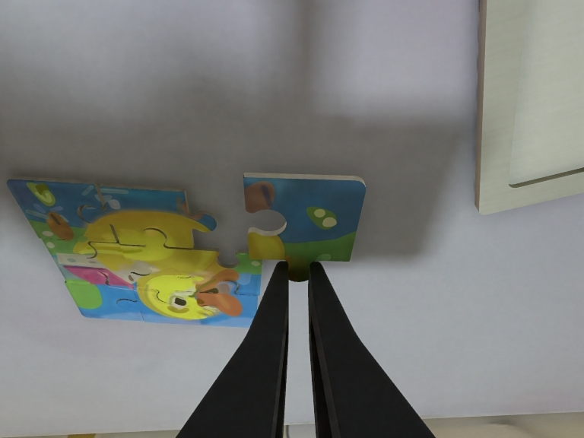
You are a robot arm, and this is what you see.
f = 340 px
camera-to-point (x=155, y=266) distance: 146 millimetres
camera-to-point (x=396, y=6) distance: 83 millimetres
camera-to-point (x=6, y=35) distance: 88 millimetres
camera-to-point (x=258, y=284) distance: 154 millimetres
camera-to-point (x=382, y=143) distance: 109 millimetres
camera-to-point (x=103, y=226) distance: 130 millimetres
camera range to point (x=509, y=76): 90 millimetres
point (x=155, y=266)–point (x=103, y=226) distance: 27 millimetres
